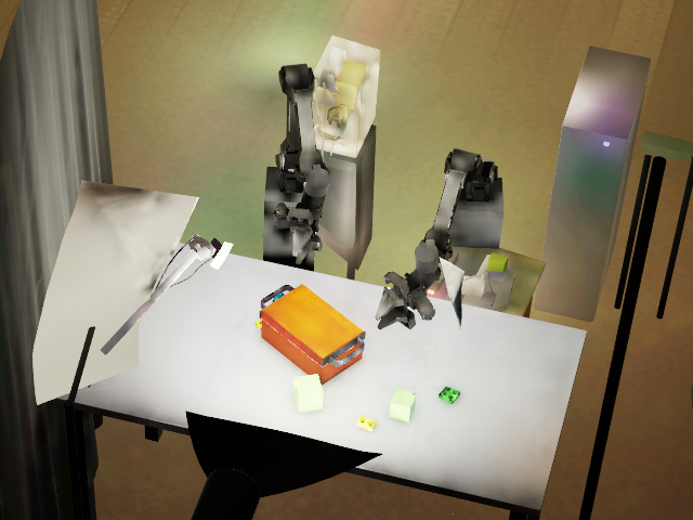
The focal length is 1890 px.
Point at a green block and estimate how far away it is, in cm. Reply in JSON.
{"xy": [401, 403], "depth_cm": 445.9}
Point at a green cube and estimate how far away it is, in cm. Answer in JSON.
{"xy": [305, 386], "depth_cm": 447.2}
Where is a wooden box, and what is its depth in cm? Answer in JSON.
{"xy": [324, 354], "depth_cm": 449.9}
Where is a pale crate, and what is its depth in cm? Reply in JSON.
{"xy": [337, 52], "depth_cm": 510.7}
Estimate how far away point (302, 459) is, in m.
4.159
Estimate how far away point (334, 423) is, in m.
4.474
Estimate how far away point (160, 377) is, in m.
4.554
